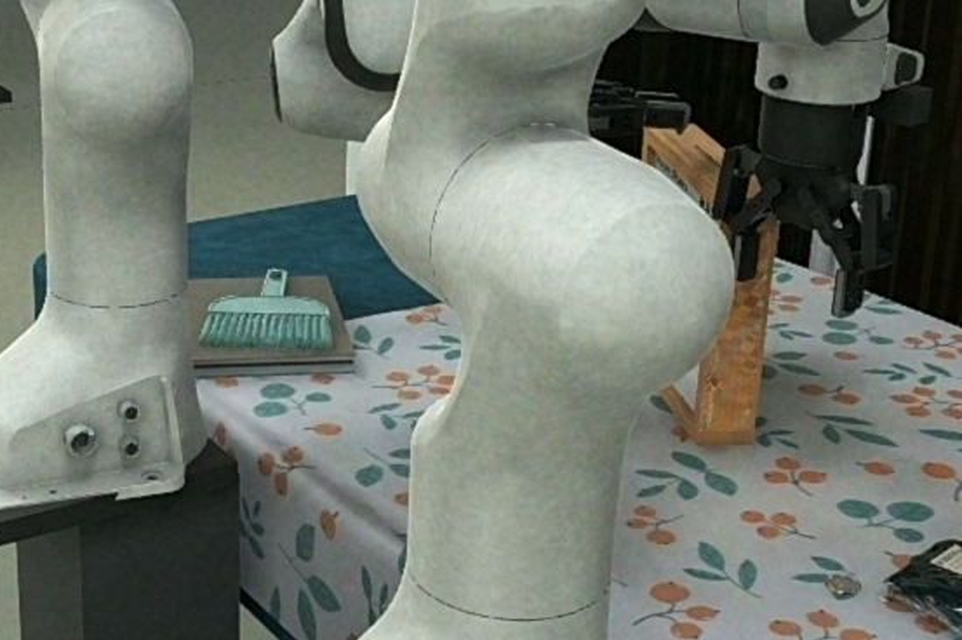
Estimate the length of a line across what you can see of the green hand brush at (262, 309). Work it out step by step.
Physical size: about 11.4 cm
Opposite edges: (209, 309), (328, 309)
Size in pixels = 328 - 209 = 119 px
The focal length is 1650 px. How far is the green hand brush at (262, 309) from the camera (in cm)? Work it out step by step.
Distance from the camera = focal length * physical size / size in pixels = 1650 * 11.4 / 119 = 158.1 cm
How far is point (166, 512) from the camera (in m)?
1.30
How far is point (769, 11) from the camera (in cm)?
108.0
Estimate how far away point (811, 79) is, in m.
1.17
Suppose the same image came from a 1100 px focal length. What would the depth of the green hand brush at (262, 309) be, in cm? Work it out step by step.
Distance from the camera = focal length * physical size / size in pixels = 1100 * 11.4 / 119 = 105.4 cm
